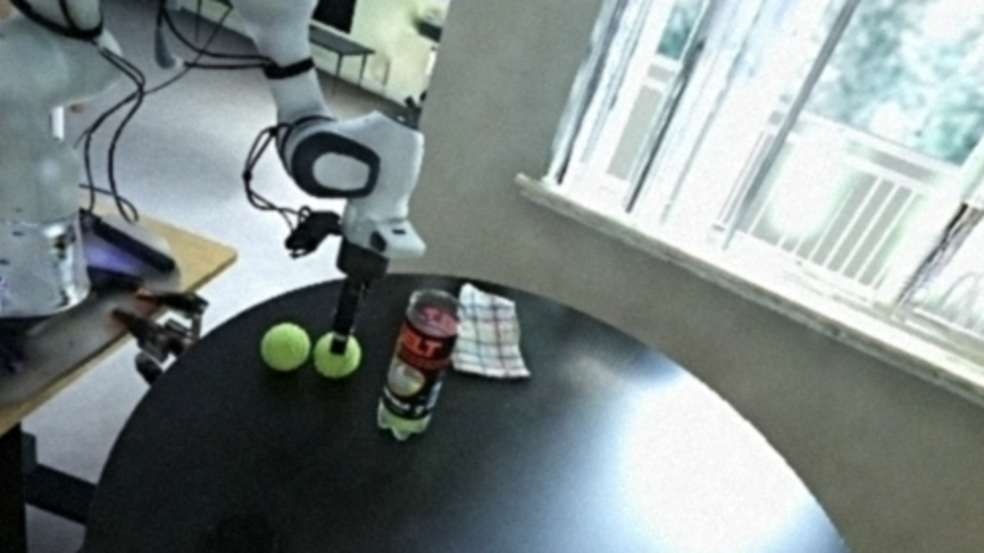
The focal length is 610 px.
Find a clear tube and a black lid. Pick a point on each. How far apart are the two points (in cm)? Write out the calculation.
Clear tube: pixel (424, 359), depth ~ 79.9 cm
Black lid: pixel (220, 552), depth ~ 64.9 cm
Offset in the image plane ~ 26.5 cm
Depth offset = 79.9 - 64.9 = 15.0 cm
Distance = sqrt(offset in the image plane**2 + depth offset**2) = sqrt(26.5**2 + 15.0**2) = 30.5 cm
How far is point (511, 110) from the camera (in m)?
1.572
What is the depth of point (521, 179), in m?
1.578
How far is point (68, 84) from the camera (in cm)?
75.6
